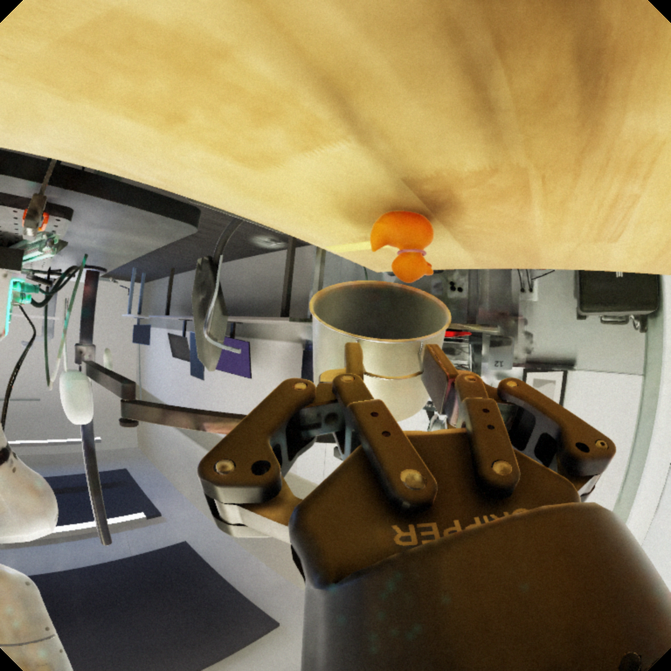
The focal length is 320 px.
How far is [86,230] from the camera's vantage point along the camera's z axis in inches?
11.34

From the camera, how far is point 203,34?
66 millimetres

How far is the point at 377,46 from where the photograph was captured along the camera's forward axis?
0.248ft

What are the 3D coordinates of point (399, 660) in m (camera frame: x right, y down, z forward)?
(0.008, 0.039, 0.023)

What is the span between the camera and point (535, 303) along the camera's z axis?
1647mm

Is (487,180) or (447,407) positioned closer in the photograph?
(447,407)

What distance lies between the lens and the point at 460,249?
0.295 m

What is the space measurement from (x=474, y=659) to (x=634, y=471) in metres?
2.015

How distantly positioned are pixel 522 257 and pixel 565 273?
5.721 ft

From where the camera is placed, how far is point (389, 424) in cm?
8.9

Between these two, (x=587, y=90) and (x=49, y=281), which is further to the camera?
(x=49, y=281)

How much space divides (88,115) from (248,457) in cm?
17.5

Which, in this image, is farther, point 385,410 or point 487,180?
point 487,180

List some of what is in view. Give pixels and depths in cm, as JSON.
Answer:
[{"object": "orange toy", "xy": [418, 235], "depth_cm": 22.0}]

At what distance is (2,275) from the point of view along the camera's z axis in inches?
8.91

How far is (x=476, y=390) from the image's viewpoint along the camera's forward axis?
0.113m

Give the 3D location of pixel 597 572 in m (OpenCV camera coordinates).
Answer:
(0.034, 0.031, 0.022)

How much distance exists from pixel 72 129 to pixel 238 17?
0.118 meters
